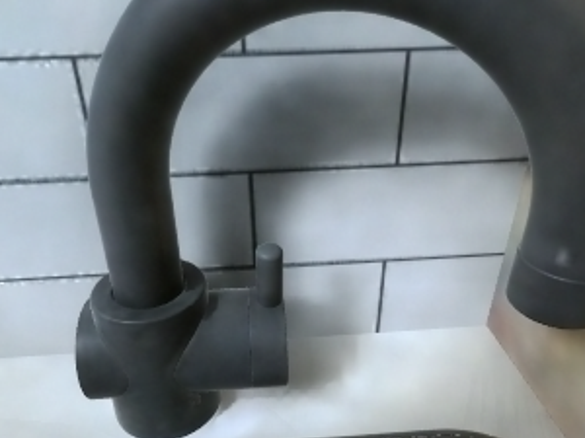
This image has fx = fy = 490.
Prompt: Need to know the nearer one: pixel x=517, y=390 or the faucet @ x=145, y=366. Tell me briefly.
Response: That's the faucet @ x=145, y=366.

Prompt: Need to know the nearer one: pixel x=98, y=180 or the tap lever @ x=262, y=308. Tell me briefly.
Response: That's pixel x=98, y=180.

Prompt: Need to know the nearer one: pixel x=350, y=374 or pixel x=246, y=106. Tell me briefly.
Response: That's pixel x=246, y=106.

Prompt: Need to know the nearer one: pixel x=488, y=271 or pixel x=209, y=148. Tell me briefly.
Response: That's pixel x=209, y=148.

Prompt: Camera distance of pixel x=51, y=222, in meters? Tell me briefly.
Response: Approximately 0.163 meters.

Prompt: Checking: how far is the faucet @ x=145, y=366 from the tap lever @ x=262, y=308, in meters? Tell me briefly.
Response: Roughly 0.037 meters in a straight line.

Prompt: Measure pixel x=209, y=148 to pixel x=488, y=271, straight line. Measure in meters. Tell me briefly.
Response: They're about 0.116 meters apart.

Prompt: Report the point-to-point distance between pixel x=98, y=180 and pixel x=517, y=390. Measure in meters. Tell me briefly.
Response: 0.153 meters

